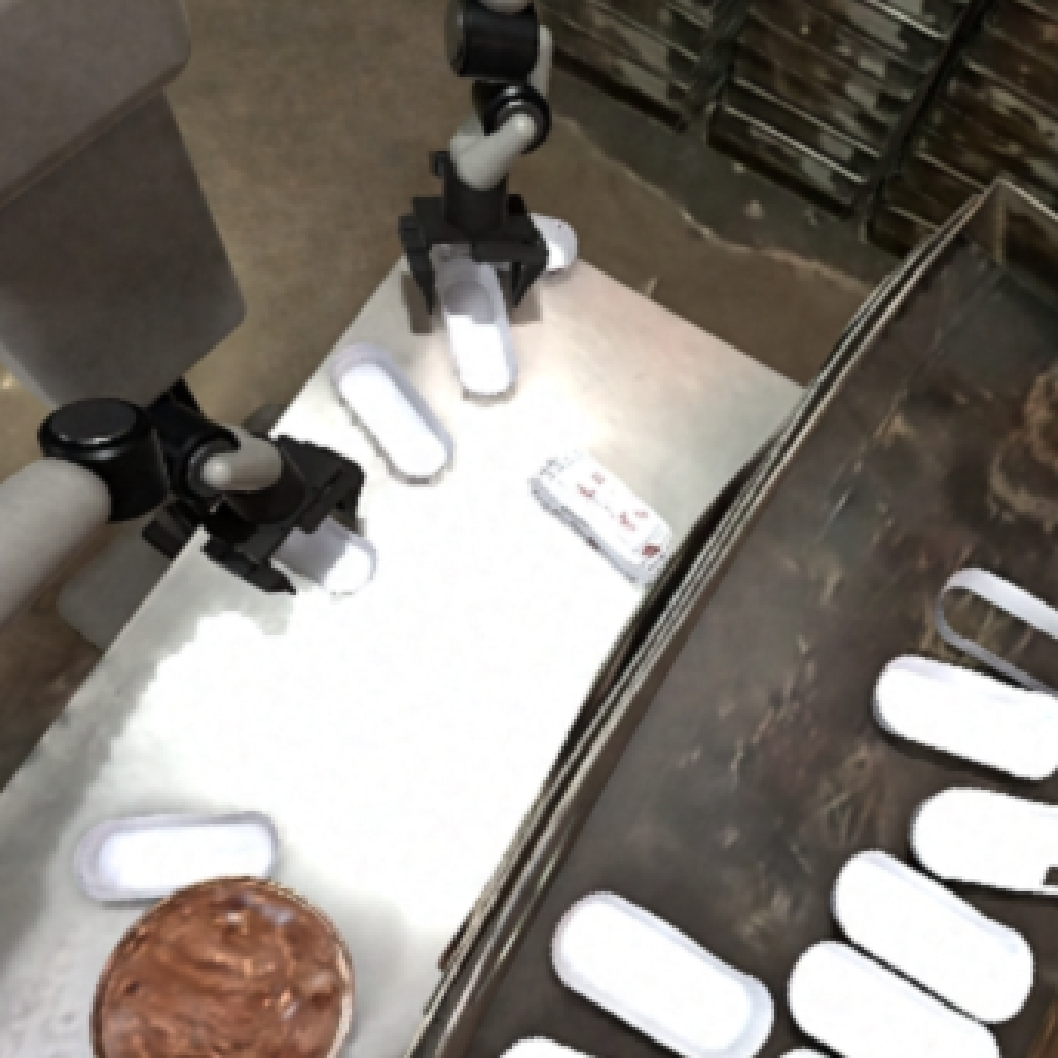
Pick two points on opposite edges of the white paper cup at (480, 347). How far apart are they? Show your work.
Real size: about 14.7 cm
Edges: (462, 259), (491, 397)
Apparent size = sqrt((491 - 462)^2 + (397 - 259)^2) = 141 px
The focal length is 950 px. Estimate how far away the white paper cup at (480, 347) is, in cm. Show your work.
Distance from the camera = focal length * real size / apparent size = 950 * 14.7 / 141 = 99.0 cm
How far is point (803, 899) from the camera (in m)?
0.66
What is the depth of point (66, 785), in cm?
79.1
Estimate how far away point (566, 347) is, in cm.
99.2
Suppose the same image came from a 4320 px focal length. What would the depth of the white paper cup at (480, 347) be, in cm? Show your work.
Distance from the camera = focal length * real size / apparent size = 4320 * 14.7 / 141 = 450.4 cm
